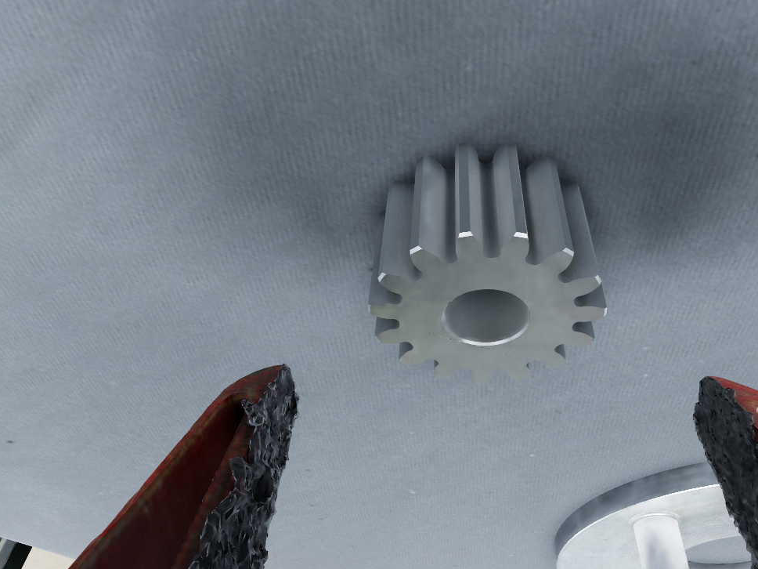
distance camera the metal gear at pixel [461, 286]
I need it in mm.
105
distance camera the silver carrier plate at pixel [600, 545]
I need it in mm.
226
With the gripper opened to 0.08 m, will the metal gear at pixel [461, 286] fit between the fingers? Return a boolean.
True
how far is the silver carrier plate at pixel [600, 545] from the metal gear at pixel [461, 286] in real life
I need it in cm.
17.0
